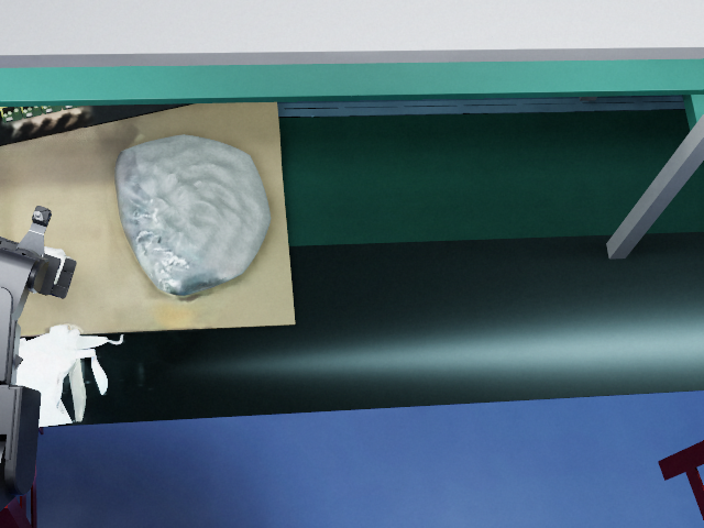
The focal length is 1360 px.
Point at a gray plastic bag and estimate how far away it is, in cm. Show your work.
Position in the image: (208, 205)
Edges: (169, 136), (219, 284)
Apparent span = √((219 − 169)² + (284 − 136)²) = 156 px
Real span ≈ 29.6 cm
Distance = focal length × real span / apparent span = 1360 × 29.6 / 156 = 258.1 cm
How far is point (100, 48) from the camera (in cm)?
156.9
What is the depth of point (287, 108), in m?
2.616
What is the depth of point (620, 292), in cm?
255.9
